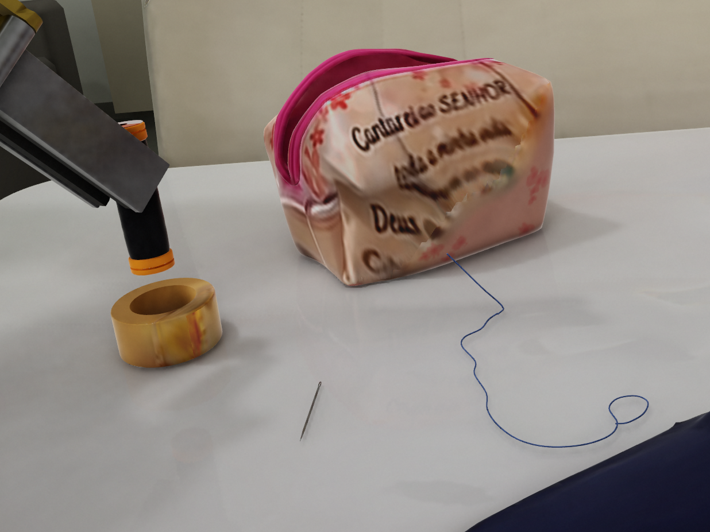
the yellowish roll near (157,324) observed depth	38.7cm
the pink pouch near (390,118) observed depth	42.1cm
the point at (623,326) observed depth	38.2cm
